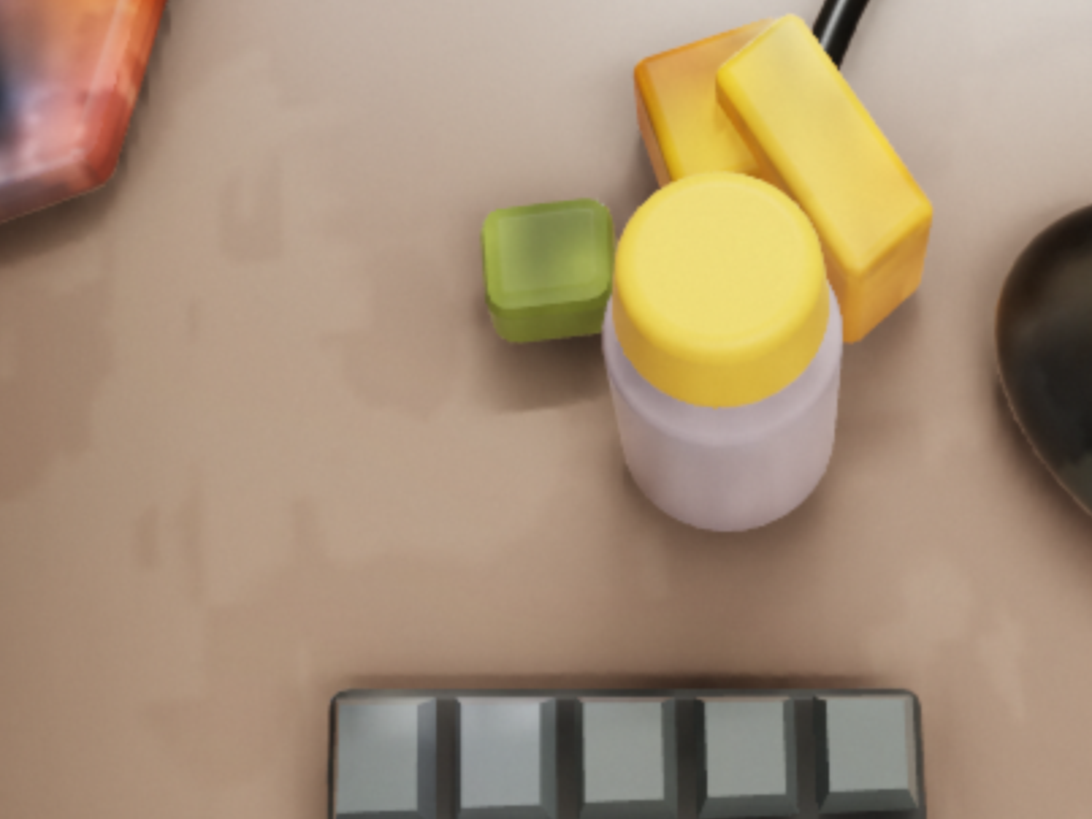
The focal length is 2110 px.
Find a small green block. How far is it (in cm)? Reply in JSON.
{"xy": [573, 264], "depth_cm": 37.1}
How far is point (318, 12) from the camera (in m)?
0.411
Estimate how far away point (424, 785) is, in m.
0.334
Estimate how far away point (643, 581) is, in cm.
36.9
